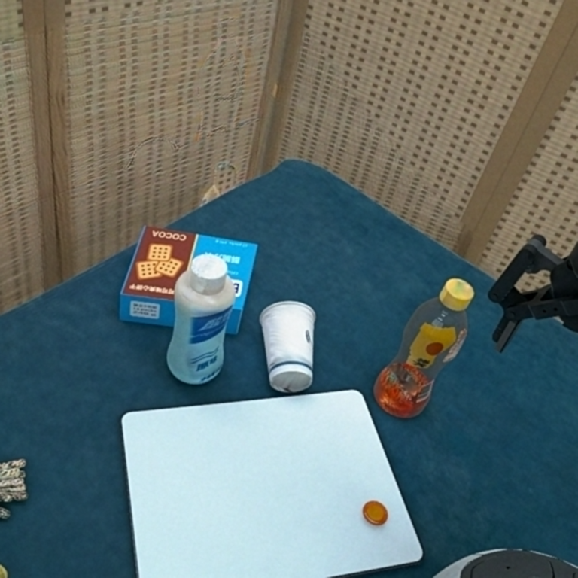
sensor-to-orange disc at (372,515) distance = 76.5cm
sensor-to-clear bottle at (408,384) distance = 84.6cm
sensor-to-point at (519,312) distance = 53.9cm
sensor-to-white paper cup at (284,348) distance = 85.5cm
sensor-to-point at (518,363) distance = 99.1cm
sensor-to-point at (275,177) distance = 118.9cm
